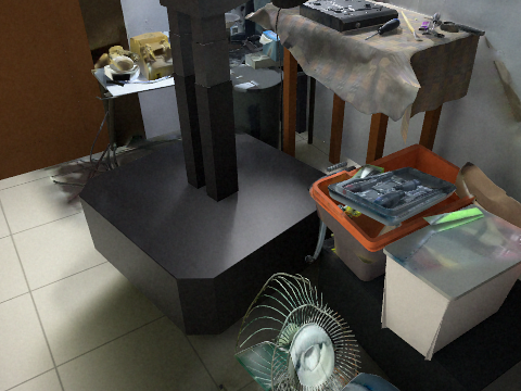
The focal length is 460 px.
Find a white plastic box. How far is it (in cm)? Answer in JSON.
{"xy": [444, 292], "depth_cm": 83.1}
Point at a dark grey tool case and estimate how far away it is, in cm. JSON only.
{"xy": [386, 197], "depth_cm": 95.0}
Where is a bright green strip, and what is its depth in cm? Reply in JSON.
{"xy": [444, 217], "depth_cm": 101.1}
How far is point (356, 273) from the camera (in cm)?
116.6
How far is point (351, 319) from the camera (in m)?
1.244
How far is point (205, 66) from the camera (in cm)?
111.0
